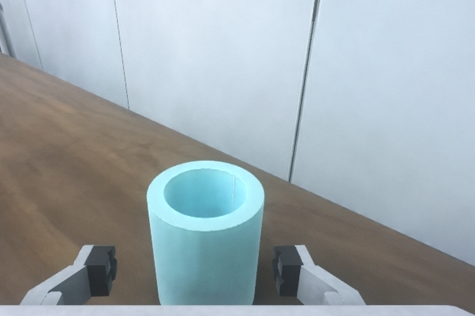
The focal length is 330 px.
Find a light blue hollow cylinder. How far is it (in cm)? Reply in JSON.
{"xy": [220, 264], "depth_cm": 16.4}
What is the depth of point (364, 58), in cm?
29.3
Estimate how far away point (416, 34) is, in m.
0.255
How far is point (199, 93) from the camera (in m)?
0.492
